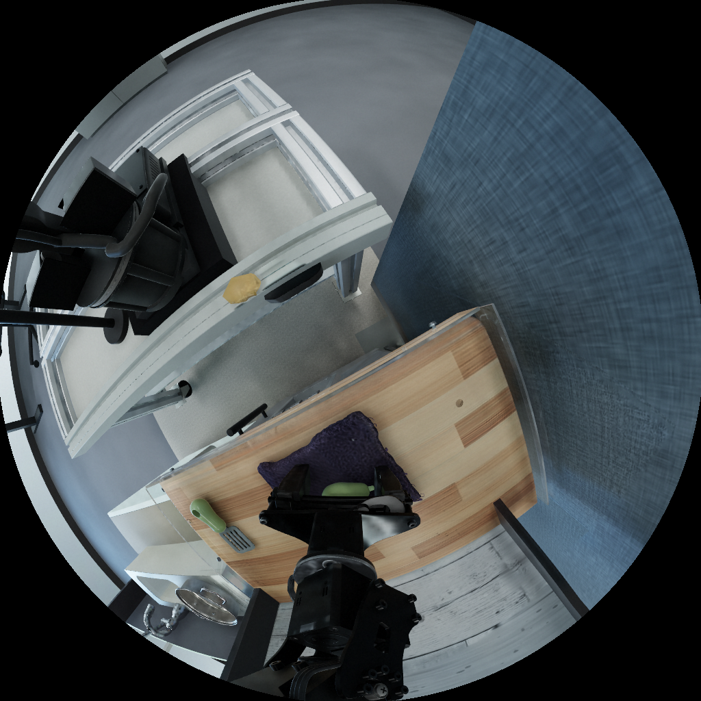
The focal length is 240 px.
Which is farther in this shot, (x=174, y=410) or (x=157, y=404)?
(x=174, y=410)

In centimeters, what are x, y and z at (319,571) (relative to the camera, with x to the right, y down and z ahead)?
(-1.4, 9.7, 7.6)

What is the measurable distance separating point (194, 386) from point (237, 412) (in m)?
0.18

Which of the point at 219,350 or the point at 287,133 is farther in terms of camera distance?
the point at 219,350

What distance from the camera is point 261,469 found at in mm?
180

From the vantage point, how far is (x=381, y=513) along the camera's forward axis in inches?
4.83

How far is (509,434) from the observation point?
19.6 cm

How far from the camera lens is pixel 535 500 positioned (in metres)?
0.20

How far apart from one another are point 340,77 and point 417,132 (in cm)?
58.5

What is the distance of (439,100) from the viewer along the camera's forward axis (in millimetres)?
673

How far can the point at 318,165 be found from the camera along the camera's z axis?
0.21 meters

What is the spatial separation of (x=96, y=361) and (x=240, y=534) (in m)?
0.35

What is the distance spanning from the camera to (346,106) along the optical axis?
675 millimetres

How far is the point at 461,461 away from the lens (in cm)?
19.6

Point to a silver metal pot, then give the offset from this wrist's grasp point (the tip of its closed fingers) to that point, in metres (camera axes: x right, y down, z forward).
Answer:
(218, 591), offset (-0.168, 0.214, -0.015)

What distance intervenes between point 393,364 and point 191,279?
0.21m

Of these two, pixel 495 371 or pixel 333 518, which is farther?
pixel 495 371

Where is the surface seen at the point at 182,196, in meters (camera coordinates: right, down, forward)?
(-0.188, -0.172, 0.188)

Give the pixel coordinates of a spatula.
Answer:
(203, 512)
